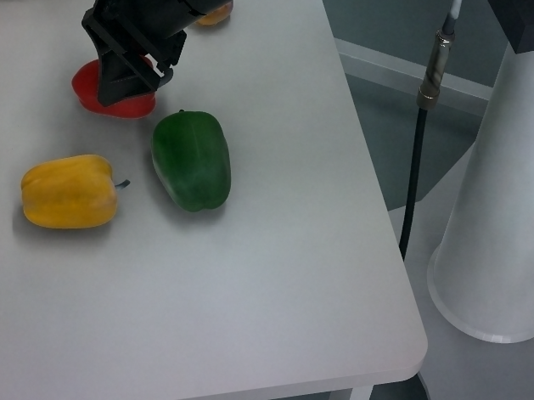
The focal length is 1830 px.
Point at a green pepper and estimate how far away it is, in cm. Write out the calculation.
Position in the image: (203, 182)
Endpoints: (183, 109), (200, 211)
Size in the image = √((200 − 183)² + (211 − 109)²) = 103 px
Physical size ≈ 10.1 cm
Depth = focal length × physical size / size in the image = 1830 × 10.1 / 103 = 179.4 cm
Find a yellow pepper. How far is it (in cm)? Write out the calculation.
Position in the image: (63, 192)
Endpoints: (22, 201), (129, 183)
Size in the image = √((129 − 22)² + (201 − 183)²) = 109 px
Physical size ≈ 10.5 cm
Depth = focal length × physical size / size in the image = 1830 × 10.5 / 109 = 176.3 cm
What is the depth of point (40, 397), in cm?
165.2
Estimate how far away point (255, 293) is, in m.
1.74
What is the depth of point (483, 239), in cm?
240.9
